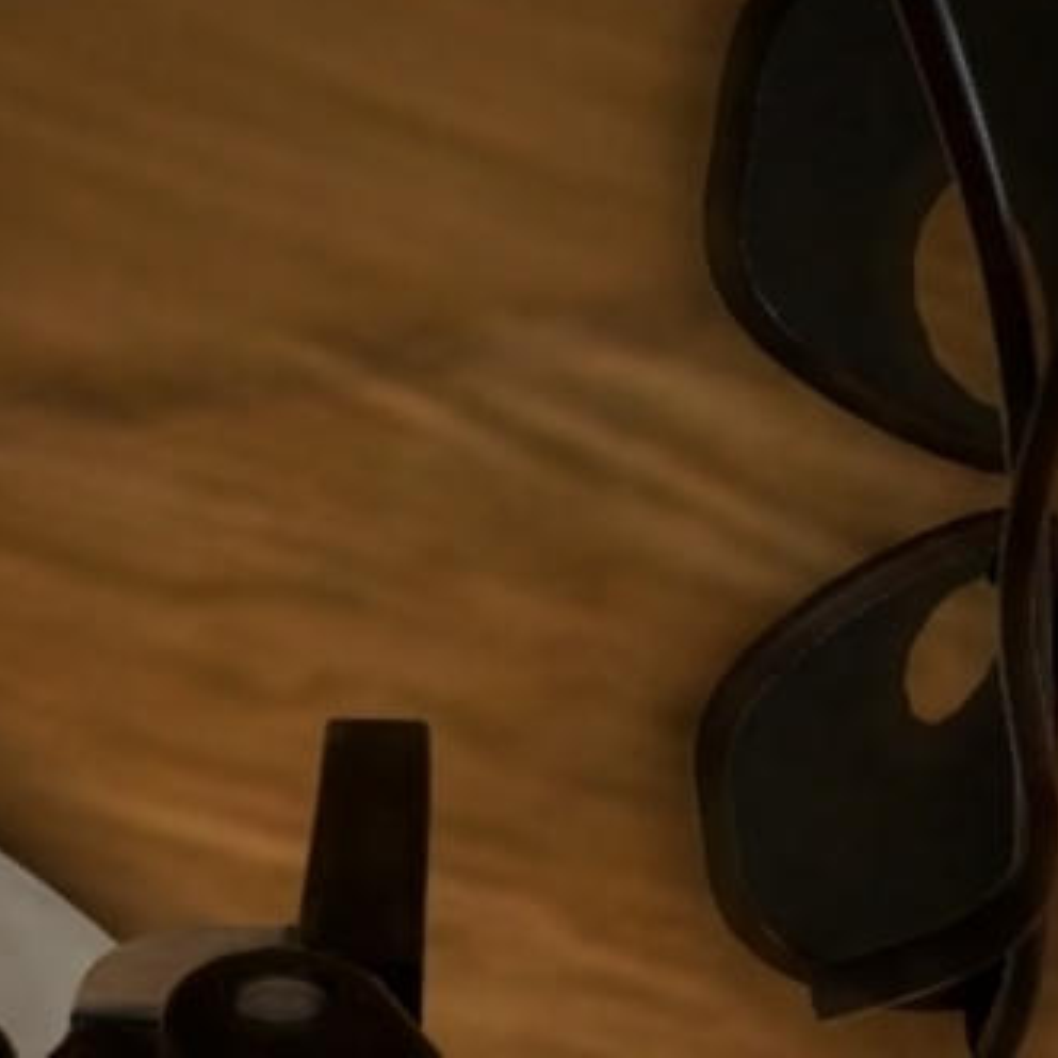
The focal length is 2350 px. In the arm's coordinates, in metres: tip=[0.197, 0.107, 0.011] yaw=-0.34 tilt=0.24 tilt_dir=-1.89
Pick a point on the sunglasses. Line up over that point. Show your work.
Sunglasses: pixel (963, 65)
Where the gripper would land: (742, 367)
Gap right in the image: about 0.013 m
Gap up in the image: about 0.038 m
Image right, in the arm's axes = (cos(yaw), sin(yaw)) = (cos(-0.34), sin(-0.34)) = (0.943, -0.333)
Image up, in the arm's axes = (-sin(yaw), cos(yaw)) = (0.333, 0.943)
Move = gap right * image right + gap up * image up = 0.013 * (0.943, -0.333) + 0.038 * (0.333, 0.943) = (0.025, 0.032) m
Target = tip + move = (0.197, 0.107) + (0.025, 0.032) = (0.222, 0.139) m
Distance to move = sqrt(0.025^2 + 0.032^2) = 0.041 m
Lined up already (within 0.02 m)? 0.041 >= 0.02, so no
